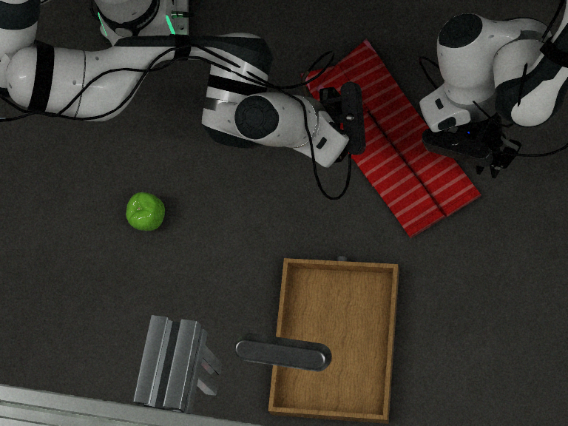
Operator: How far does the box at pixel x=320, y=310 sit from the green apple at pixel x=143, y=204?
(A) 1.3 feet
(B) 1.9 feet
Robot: A
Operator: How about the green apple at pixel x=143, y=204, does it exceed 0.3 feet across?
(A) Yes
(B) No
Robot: B
